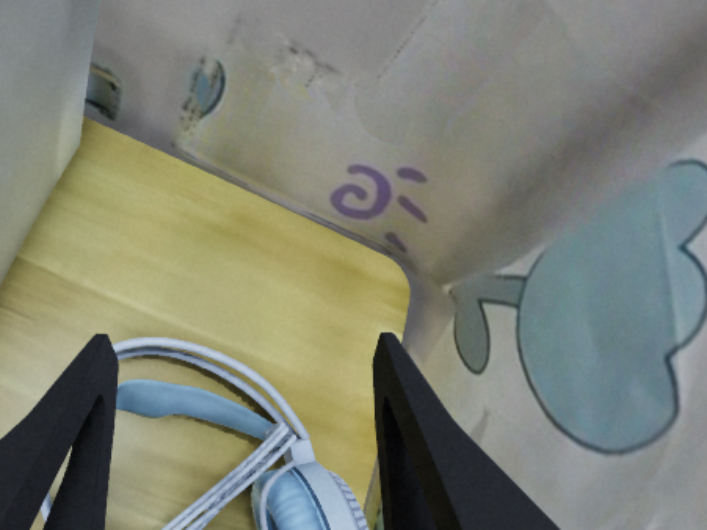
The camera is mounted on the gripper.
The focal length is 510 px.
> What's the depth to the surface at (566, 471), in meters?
0.220 meters
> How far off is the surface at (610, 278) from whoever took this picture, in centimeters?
23.7 centimeters
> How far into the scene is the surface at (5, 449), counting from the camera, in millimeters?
72 millimeters
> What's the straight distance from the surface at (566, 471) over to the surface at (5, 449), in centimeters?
23.3 centimeters
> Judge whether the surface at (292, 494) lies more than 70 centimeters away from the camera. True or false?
false
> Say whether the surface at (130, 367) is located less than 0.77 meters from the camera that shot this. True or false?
true
